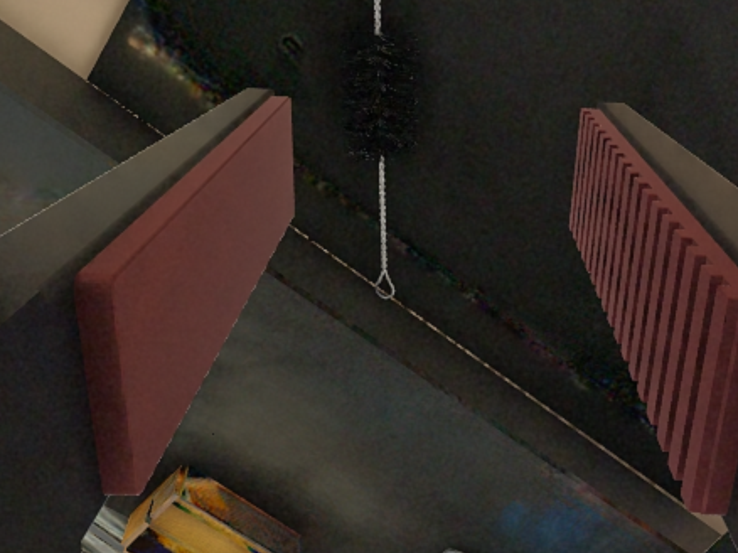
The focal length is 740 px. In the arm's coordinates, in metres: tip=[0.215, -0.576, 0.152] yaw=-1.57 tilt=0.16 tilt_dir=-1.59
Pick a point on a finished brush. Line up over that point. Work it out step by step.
Finished brush: at (374, 88)
Where the gripper would land: (382, 53)
Error right in the picture ≈ -0.003 m
Error up in the picture ≈ -0.011 m
Picture right, in the arm's axes = (cos(yaw), sin(yaw)) = (cos(-1.57), sin(-1.57)) = (0.001, -1.000)
Picture up, in the arm's axes = (-sin(yaw), cos(yaw)) = (1.000, 0.001)
Move = error right · picture right + error up · picture up = -0.003 · (0.001, -1.000) + (-0.011) · (1.000, 0.001) = (-0.011, 0.003) m
Goal = tip + move = (0.215, -0.576) + (-0.011, 0.003) = (0.204, -0.573) m
Length of the move = √((-0.011)² + 0.003²) = 0.011 m
Lined up to begin with (within 0.02 m)? 0.011 < 0.02, so yes
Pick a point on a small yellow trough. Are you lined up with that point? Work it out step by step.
Small yellow trough: at (182, 531)
Where the gripper would land: (382, 53)
Error right in the picture ≈ -0.068 m
Error up in the picture ≈ -0.154 m
Picture right, in the arm's axes = (cos(yaw), sin(yaw)) = (cos(-1.57), sin(-1.57)) = (0.001, -1.000)
Picture up, in the arm's axes = (-sin(yaw), cos(yaw)) = (1.000, 0.001)
Move = error right · picture right + error up · picture up = -0.068 · (0.001, -1.000) + (-0.154) · (1.000, 0.001) = (-0.154, 0.068) m
Goal = tip + move = (0.215, -0.576) + (-0.154, 0.068) = (0.061, -0.508) m
Length of the move = √((-0.154)² + 0.068²) = 0.168 m
Lined up (within 0.02 m)? 0.168 ≥ 0.02, so no
